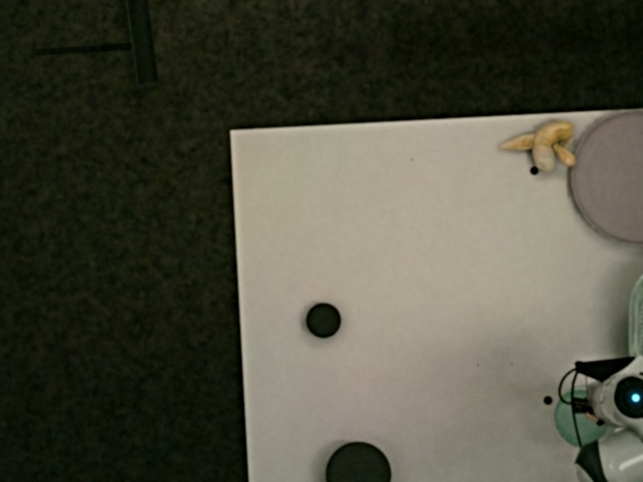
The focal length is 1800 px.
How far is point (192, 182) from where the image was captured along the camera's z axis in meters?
4.228

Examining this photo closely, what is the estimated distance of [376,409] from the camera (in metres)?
3.429

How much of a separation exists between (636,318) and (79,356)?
1.402 m

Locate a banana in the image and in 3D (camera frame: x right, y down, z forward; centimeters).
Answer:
[560,134], at (45.9, -20.5, 346.1)

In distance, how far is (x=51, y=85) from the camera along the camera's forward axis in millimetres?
4255

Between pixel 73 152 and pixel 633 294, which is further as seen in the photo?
pixel 73 152

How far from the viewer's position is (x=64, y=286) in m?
4.197

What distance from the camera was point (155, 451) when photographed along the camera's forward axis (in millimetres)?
4151

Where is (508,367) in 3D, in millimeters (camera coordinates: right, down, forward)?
(357, 242, 3440)

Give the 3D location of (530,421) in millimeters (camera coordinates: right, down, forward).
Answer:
(398, 343, 3427)

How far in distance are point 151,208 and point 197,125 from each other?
0.225 metres

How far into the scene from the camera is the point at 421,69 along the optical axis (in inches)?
167.88

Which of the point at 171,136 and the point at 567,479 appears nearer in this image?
the point at 567,479

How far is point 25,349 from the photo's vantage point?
4179mm

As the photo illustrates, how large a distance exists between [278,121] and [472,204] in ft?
2.919

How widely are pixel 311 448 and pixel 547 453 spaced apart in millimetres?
448

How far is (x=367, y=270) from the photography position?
3.461m
